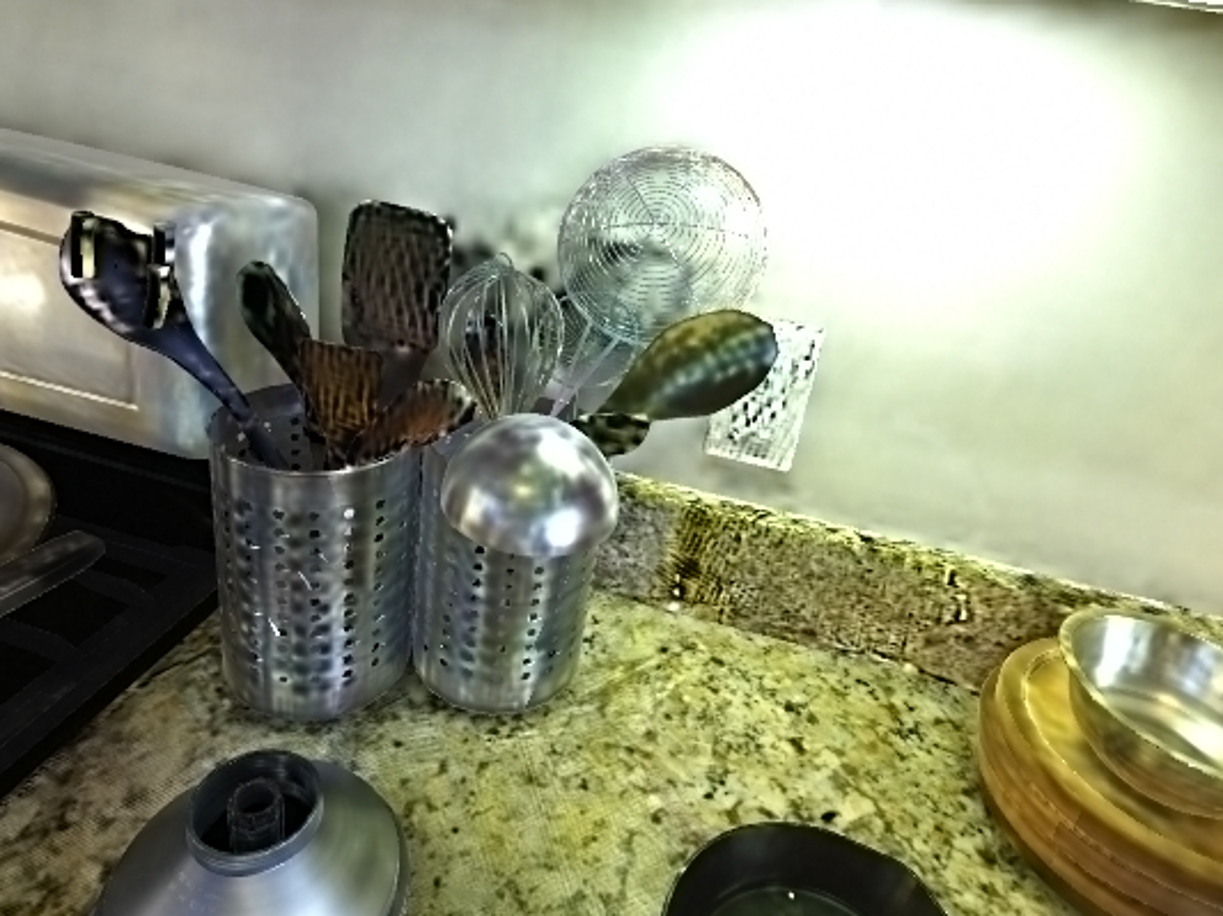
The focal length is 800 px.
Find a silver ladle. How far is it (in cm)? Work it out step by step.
Pixel: (547, 485)
Endpoints: (440, 490), (614, 481)
Size in pixels = √((614 - 440)² + (490 - 481)²) = 174 px
Physical size ≈ 8.1 cm
Distance from the camera = focal length · physical size / size in pixels = 800 · 8.1 / 174 = 37.2 cm
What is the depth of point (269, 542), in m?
0.444
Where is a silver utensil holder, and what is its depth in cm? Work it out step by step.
Pixel: (304, 692)
Endpoints: (215, 558), (414, 543)
Size in pixels = √((414 - 215)² + (558 - 543)²) = 200 px
Physical size ≈ 11.4 cm
Distance from the camera = focal length · physical size / size in pixels = 800 · 11.4 / 200 = 45.6 cm
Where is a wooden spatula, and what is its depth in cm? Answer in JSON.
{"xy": [343, 402], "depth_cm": 46.7}
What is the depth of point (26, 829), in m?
0.416
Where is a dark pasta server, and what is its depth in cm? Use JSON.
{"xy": [145, 292], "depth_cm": 43.5}
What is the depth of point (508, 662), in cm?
50.6
